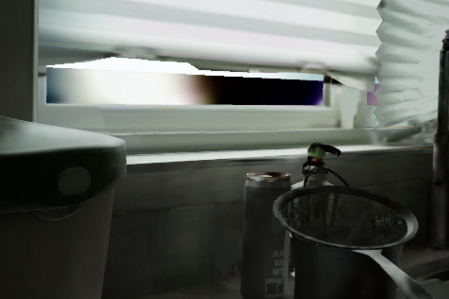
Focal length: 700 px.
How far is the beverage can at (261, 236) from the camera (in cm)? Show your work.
Physical span: about 5.7 cm
Endpoints: (243, 236), (289, 238)
Span in the image = sqrt((289 - 243)^2 + (238 - 236)^2) = 46 px
Depth = focal length * physical span / span in the image = 700 * 5.7 / 46 = 86.7 cm
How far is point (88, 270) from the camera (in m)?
0.51
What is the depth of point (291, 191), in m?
0.51
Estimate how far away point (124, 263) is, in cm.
85.9
